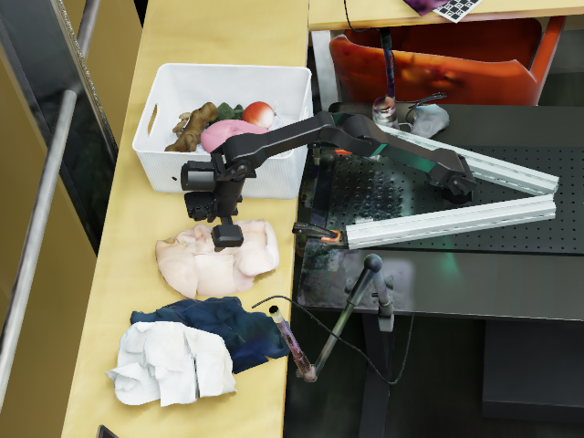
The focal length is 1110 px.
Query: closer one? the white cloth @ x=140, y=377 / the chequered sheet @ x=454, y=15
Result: the white cloth
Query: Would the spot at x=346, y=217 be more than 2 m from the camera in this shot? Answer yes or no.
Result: yes
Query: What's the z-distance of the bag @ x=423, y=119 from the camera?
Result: approx. 2.63 m
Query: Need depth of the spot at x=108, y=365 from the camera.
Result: approx. 2.38 m
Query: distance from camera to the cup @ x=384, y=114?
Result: approx. 2.60 m
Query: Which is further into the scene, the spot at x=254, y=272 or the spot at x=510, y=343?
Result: the spot at x=510, y=343
